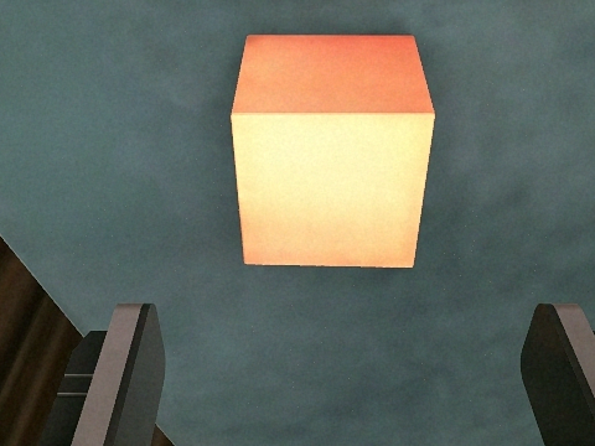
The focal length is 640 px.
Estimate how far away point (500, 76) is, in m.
0.204
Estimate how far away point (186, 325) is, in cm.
27.8
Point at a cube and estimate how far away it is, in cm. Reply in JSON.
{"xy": [304, 167], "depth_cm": 16.7}
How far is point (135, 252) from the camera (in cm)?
25.2
